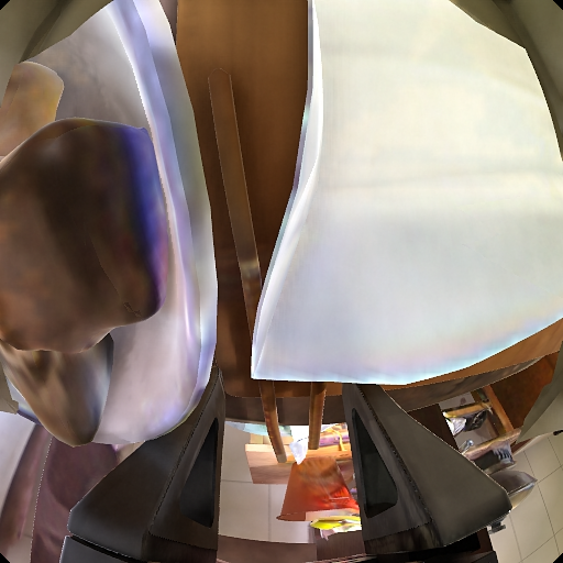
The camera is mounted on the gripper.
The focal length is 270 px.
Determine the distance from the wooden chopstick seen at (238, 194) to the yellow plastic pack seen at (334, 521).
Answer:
approx. 65 cm
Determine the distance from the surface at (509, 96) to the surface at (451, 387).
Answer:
approx. 17 cm
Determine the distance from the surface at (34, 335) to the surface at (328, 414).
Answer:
approx. 16 cm
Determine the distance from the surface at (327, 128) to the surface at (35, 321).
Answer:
approx. 7 cm
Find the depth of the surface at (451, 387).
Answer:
approx. 15 cm
